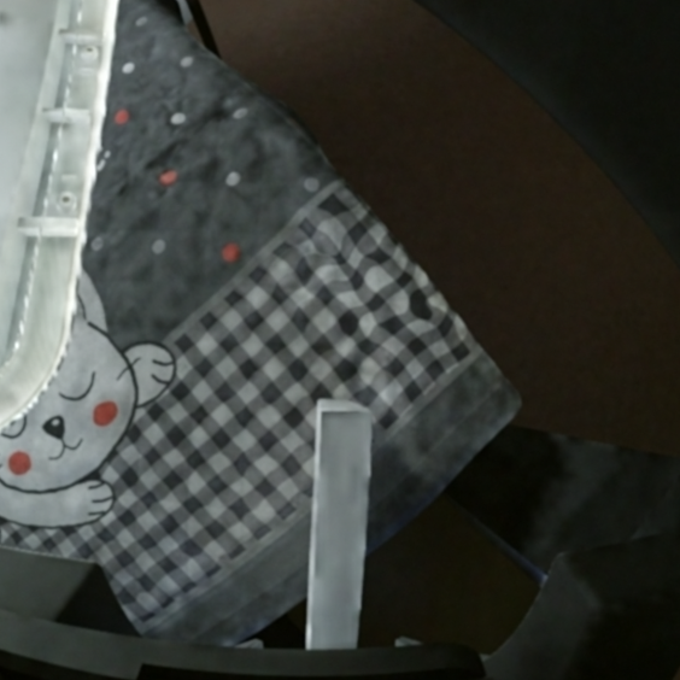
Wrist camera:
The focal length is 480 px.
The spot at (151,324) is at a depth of 28.0cm.
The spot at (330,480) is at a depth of 18.0cm.
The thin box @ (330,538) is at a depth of 17.8cm.
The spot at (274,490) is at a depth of 27.3cm.
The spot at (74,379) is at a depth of 27.2cm.
